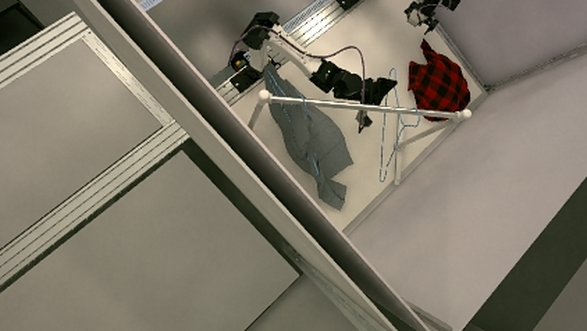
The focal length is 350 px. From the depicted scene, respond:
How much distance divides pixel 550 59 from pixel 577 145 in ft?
2.65

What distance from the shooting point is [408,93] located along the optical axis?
164.7cm

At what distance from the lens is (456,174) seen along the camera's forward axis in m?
1.21

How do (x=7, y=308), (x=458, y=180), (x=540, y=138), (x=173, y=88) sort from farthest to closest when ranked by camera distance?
(x=7, y=308) > (x=458, y=180) > (x=540, y=138) > (x=173, y=88)

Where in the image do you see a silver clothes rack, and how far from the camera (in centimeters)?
(462, 116), 106.2 centimeters

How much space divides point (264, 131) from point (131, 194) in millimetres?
560

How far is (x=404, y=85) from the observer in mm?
1648

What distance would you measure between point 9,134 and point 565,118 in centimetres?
182.6

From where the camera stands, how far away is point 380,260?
1097 millimetres

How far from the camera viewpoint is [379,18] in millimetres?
1658

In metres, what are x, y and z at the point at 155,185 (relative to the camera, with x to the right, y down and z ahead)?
(-0.520, 0.081, 1.437)

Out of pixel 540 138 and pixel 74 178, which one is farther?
pixel 74 178

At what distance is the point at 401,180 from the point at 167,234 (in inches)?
40.32

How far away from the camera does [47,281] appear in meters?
1.35

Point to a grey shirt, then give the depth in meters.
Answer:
(317, 136), 1.552 meters

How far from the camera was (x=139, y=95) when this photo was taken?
4.808 feet

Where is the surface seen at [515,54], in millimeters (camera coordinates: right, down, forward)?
(1006, -500, 1508)

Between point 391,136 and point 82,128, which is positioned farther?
point 391,136

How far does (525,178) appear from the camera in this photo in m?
0.85
